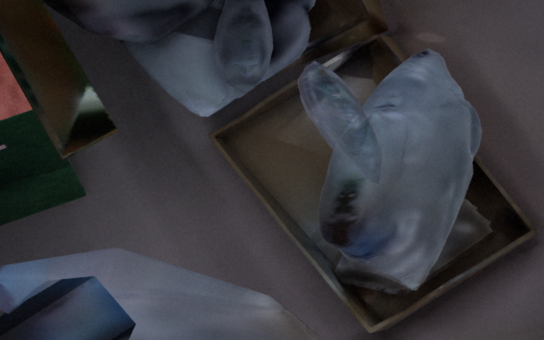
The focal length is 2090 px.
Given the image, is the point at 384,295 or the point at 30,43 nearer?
the point at 30,43

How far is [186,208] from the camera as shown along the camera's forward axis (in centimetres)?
179.4

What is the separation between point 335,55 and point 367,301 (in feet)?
0.741

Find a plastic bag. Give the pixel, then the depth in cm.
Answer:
(416, 173), 165.1 cm

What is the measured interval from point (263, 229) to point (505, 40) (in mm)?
269

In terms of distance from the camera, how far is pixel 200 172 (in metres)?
1.804

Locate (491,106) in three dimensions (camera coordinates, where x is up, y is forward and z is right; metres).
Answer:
(0.054, 1.802, 0.189)

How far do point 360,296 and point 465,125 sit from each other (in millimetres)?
171

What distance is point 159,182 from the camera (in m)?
1.804

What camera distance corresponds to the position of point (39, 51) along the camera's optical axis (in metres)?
1.599

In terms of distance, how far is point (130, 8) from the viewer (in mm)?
1711

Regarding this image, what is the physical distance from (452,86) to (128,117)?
0.966 feet

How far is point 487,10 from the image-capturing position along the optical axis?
1.831 m

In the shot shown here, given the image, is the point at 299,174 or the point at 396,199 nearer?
the point at 396,199

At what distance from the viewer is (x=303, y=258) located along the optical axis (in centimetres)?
177.1

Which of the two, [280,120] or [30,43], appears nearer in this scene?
[30,43]

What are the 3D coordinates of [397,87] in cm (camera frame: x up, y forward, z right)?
(6.7, 169.1, 10.1)

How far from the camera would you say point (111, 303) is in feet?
5.659
